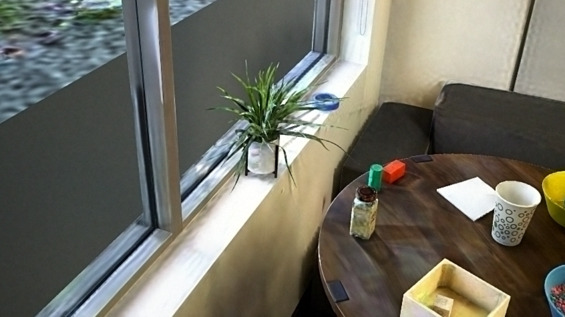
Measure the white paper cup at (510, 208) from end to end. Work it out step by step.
Real span ≈ 13.3 cm
Edge pixels: (495, 240), (524, 182)
Apparent span = √((524 − 495)² + (240 − 182)²) = 65 px
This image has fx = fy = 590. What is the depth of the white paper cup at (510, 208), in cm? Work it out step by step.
Depth = focal length × real span / apparent span = 590 × 13.3 / 65 = 120.7 cm
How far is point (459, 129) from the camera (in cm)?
245.4
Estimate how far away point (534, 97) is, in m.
2.525
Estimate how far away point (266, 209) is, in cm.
172.5
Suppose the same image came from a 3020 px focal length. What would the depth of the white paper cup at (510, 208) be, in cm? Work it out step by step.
Depth = focal length × real span / apparent span = 3020 × 13.3 / 65 = 617.9 cm
